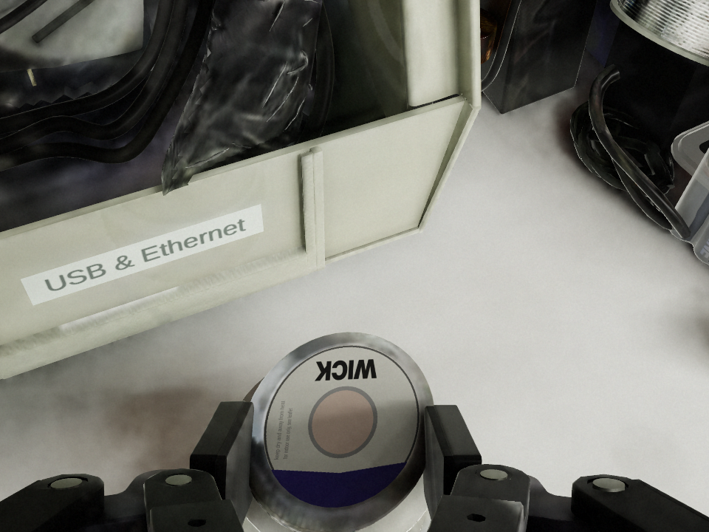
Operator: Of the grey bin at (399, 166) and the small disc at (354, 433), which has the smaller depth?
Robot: small disc
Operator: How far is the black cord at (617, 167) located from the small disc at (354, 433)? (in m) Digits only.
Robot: 0.198
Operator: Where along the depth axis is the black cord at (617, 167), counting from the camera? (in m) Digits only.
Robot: 0.339
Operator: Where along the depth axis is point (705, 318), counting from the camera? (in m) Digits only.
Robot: 0.311
